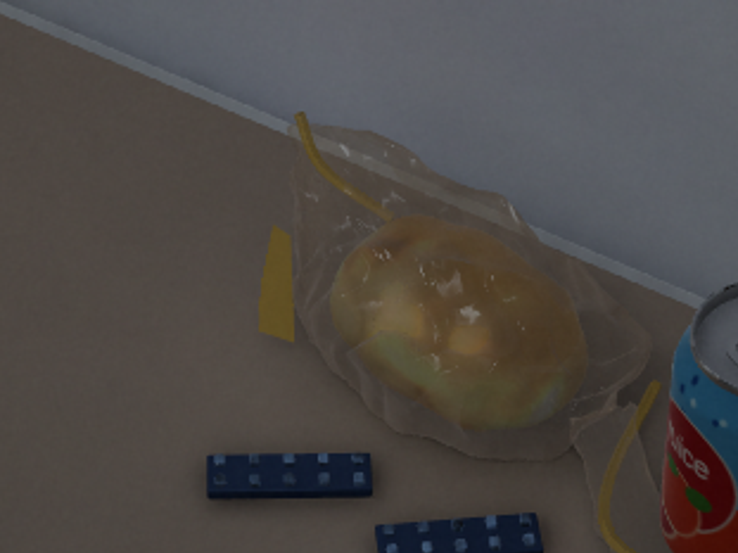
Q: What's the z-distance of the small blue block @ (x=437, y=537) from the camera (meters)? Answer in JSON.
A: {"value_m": 1.49}
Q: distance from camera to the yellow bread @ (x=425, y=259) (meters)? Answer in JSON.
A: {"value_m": 1.51}
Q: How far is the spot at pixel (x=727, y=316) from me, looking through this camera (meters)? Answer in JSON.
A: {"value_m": 1.44}
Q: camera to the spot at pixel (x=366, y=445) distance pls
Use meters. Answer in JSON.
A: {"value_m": 1.52}
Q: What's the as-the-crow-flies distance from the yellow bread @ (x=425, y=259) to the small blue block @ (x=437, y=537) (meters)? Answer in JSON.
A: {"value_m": 0.09}
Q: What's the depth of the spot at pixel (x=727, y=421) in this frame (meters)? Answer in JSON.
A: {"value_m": 1.42}
